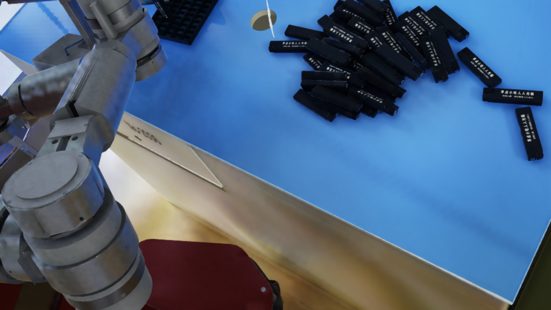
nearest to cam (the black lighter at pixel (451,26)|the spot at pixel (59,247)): spot at pixel (59,247)
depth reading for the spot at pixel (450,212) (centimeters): 72.8
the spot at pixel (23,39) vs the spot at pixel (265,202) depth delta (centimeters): 15.0
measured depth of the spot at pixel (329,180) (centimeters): 79.8
